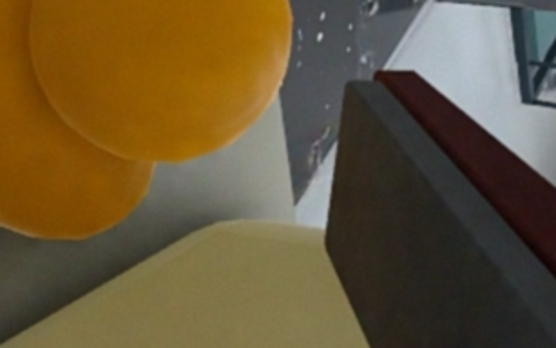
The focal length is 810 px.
Is the camera more than 30 cm away from the point at x=162, y=260? True or false? False
Which is nearer to us in this shot, the black rack @ x=522, y=44 or the point at x=96, y=136? The point at x=96, y=136
Report the depth value at the point at x=80, y=0. Round it. 8 cm
